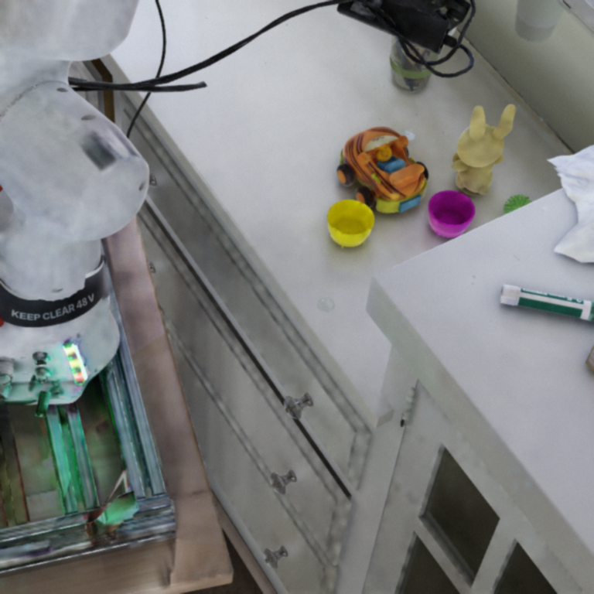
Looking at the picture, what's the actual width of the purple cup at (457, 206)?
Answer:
6 cm
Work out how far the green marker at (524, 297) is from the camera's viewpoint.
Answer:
130 cm
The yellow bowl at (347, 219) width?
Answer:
6 cm
